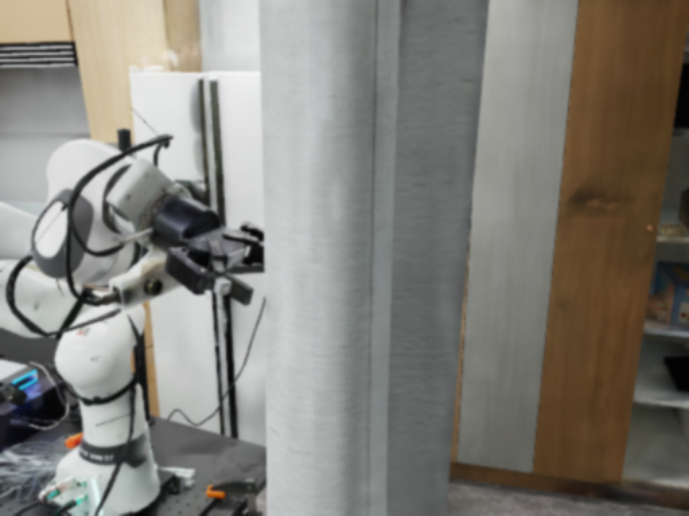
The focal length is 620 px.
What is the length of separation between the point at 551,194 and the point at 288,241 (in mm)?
1766

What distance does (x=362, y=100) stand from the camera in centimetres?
58.8

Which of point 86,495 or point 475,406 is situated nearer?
point 86,495

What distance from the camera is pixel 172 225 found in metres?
0.715

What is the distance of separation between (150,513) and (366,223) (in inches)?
34.52

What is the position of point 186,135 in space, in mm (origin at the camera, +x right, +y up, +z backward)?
(-591, 460, -2330)

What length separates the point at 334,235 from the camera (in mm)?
616

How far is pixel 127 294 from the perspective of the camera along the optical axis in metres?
0.737

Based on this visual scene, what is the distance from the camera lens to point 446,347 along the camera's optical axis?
995 millimetres

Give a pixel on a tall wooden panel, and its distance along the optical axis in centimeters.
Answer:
[592,260], 223.0 centimeters

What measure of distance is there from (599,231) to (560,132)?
0.379 m

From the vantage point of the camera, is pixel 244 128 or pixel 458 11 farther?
pixel 244 128

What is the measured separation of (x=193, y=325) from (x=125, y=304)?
187.3 cm

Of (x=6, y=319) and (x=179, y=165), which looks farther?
(x=179, y=165)

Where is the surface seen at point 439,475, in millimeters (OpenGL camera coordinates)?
(163, -374, -1074)

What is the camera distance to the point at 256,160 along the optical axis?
2290mm

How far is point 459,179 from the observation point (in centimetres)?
90.5

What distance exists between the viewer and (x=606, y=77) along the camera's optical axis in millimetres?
2057
